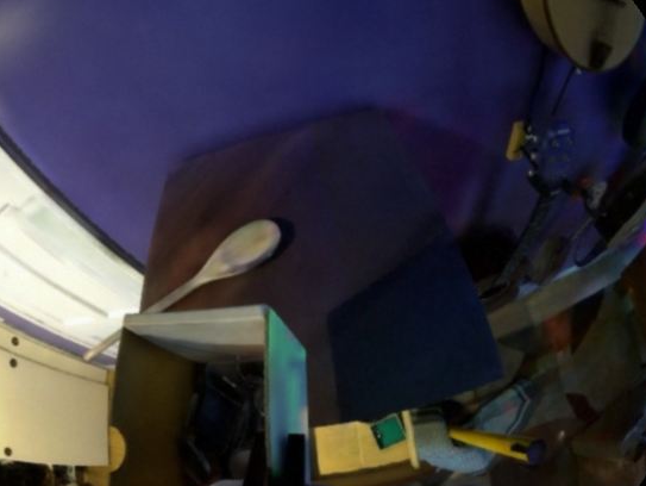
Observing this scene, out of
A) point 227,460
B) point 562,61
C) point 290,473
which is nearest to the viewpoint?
point 290,473

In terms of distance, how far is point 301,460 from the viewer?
80 mm

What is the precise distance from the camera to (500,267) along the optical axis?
0.703 meters

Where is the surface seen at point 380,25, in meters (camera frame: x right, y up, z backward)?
(0.088, 0.308, -0.319)

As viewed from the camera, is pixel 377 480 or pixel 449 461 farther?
pixel 449 461

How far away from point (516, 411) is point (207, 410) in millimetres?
1788

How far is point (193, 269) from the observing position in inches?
12.02

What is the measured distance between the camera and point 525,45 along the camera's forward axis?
0.338 metres

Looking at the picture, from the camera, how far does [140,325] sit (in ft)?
0.361

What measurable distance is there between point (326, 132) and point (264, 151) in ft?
0.312

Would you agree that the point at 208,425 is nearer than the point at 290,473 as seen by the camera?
No

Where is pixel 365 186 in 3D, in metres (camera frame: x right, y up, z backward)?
(0.051, 0.066, -0.329)

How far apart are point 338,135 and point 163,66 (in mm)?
278

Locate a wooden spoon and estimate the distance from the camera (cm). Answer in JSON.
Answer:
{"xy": [237, 256], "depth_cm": 29.7}

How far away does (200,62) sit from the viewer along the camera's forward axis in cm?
32.0

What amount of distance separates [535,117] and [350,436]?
860 millimetres

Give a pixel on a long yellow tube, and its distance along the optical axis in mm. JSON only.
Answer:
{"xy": [493, 442], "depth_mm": 637}

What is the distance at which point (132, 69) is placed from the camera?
0.963 feet

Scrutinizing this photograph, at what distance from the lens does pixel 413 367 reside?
0.215m
